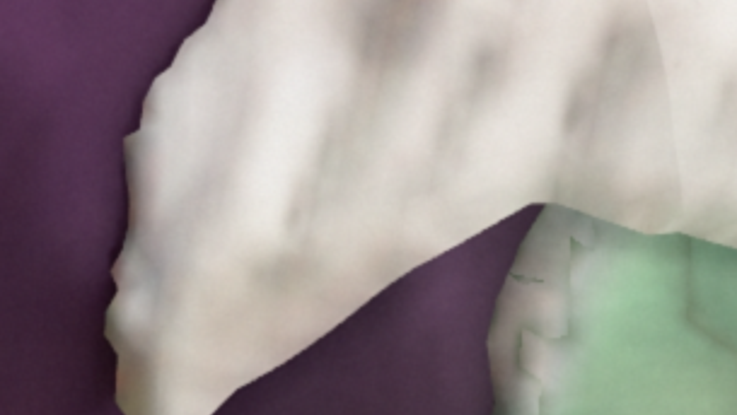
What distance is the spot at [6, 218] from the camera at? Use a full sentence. The spot at [6, 218] lies at roughly 32 centimeters from the camera.
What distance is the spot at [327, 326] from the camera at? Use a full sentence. The spot at [327, 326] lies at roughly 31 centimeters from the camera.
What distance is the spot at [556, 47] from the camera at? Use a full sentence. The spot at [556, 47] lies at roughly 26 centimeters from the camera.
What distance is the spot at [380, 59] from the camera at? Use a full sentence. The spot at [380, 59] lies at roughly 28 centimeters from the camera.
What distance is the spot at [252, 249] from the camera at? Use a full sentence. The spot at [252, 249] lies at roughly 28 centimeters from the camera.
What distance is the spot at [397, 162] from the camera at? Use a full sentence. The spot at [397, 162] lies at roughly 27 centimeters from the camera.
